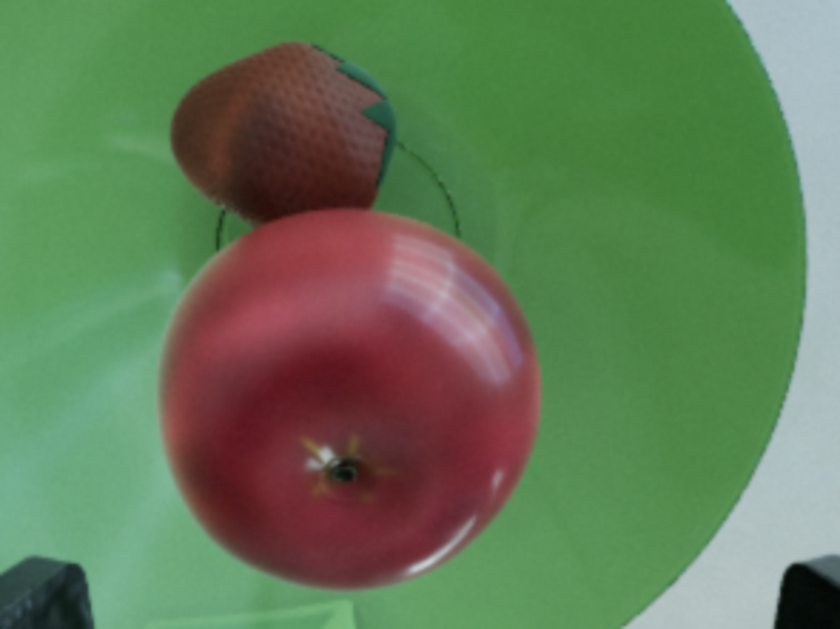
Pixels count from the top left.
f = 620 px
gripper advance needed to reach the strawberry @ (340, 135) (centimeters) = 4.6
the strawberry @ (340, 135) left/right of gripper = left
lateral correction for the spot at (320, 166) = left
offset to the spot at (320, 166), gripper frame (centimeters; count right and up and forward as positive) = (-2.0, 6.6, 4.7)
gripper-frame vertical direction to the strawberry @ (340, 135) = up
